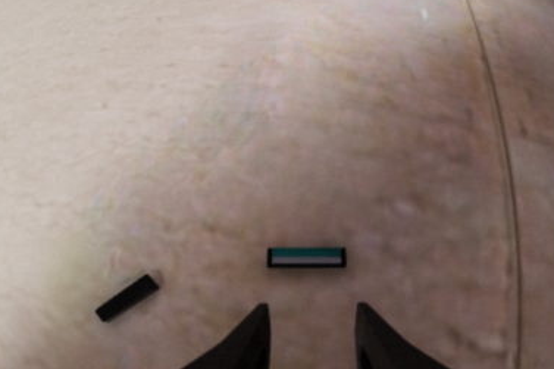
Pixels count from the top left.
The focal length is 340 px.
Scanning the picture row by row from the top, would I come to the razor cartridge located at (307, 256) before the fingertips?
Yep.

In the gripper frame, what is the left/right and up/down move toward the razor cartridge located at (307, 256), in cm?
Shift 0.2 centimeters left and 1.4 centimeters down.

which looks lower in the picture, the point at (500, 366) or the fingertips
In the picture, the point at (500, 366) appears lower than the fingertips.

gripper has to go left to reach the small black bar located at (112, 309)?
Yep.

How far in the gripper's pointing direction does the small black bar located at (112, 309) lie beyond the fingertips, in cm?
Still 3.6 centimeters.

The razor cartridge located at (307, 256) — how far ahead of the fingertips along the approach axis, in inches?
Around 2.4 inches forward.

